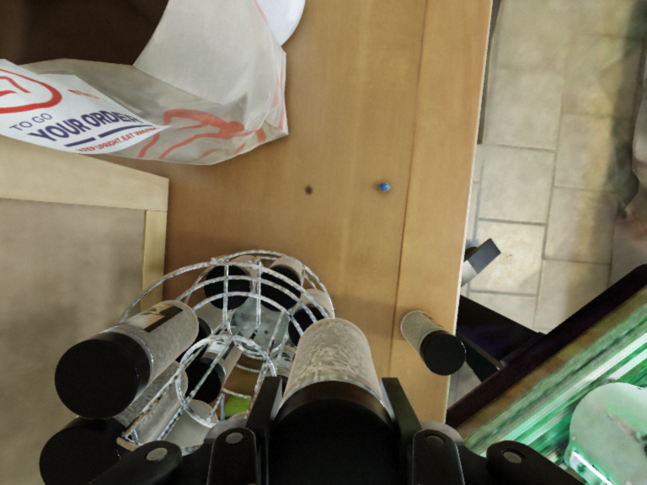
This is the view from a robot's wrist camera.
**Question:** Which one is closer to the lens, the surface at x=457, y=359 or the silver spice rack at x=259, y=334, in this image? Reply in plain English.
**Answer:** Should be the surface at x=457, y=359.

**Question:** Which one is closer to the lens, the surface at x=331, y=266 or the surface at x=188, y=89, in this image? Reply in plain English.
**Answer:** Should be the surface at x=188, y=89.

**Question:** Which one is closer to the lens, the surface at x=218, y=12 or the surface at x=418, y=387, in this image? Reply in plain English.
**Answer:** Should be the surface at x=218, y=12.

